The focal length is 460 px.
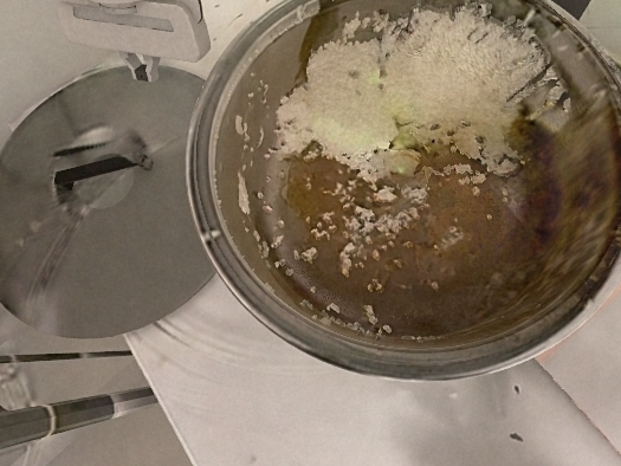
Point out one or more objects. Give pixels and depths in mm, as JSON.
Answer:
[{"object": "large steel pot", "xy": [448, 135], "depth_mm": 666}]

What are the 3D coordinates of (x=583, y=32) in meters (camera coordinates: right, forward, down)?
(0.313, 0.482, -0.230)

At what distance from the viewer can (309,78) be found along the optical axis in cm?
67.5

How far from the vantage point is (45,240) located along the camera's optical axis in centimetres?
71.4

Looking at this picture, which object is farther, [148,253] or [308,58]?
[148,253]

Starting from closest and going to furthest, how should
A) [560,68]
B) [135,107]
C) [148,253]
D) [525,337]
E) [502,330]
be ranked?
[525,337], [502,330], [560,68], [148,253], [135,107]

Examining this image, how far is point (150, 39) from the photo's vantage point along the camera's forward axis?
21.56 inches

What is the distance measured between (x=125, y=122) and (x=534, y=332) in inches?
25.83

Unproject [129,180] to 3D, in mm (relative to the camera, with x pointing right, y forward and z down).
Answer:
(-280, 714, -87)

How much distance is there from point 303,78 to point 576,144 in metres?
0.385

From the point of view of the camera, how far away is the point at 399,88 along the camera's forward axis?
2.218 ft

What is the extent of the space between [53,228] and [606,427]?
0.790m

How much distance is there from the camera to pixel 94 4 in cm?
53.0

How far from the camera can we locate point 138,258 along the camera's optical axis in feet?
2.258

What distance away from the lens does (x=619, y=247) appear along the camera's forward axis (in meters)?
0.426

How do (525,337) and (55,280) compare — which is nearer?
(525,337)

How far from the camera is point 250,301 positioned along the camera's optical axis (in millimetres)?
469

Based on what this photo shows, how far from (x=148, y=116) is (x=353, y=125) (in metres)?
0.339
